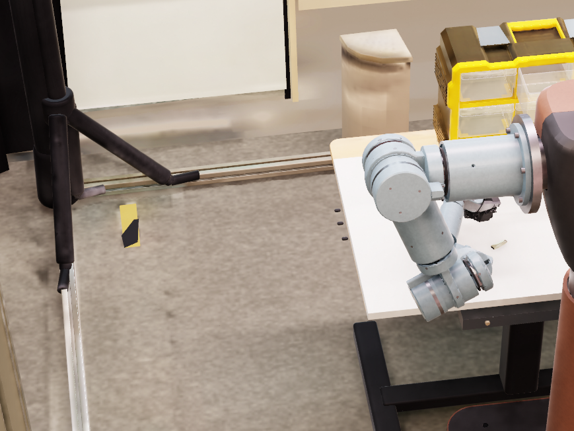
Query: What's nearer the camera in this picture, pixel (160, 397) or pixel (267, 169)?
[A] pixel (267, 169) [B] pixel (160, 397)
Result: B
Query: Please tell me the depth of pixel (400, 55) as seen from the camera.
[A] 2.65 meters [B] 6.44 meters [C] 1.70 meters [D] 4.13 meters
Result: D
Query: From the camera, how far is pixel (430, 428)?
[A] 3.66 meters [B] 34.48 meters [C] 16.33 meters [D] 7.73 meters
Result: A
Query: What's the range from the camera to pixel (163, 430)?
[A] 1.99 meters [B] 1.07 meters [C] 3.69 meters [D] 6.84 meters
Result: C
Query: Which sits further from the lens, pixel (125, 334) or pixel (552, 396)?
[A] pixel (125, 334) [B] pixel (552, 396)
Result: A
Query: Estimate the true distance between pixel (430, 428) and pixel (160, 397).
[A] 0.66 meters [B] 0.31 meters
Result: A
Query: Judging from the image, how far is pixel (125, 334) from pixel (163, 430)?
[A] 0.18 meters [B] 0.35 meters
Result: B
